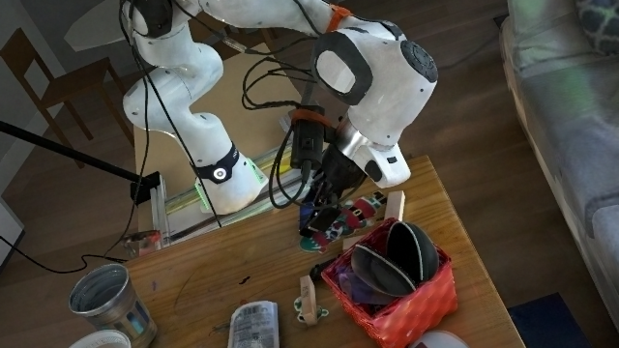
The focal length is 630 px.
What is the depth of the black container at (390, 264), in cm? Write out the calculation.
Real span ≈ 9.5 cm
Endpoints: (363, 281), (431, 241)
Span in pixels = √((431 − 363)² + (281 − 241)²) = 79 px
Distance from the camera = focal length × real span / span in pixels = 630 × 9.5 / 79 = 75.8 cm
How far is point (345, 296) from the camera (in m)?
0.79
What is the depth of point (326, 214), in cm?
96.3
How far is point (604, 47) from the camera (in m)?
2.13
